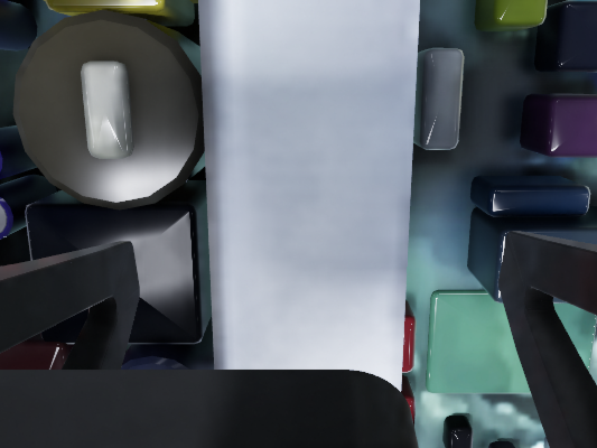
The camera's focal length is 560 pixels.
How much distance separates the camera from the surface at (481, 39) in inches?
8.0 inches
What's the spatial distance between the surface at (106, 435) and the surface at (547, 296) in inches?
3.7 inches
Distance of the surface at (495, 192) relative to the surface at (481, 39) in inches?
2.2 inches
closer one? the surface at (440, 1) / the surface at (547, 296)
the surface at (547, 296)
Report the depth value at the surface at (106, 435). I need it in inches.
1.7 inches
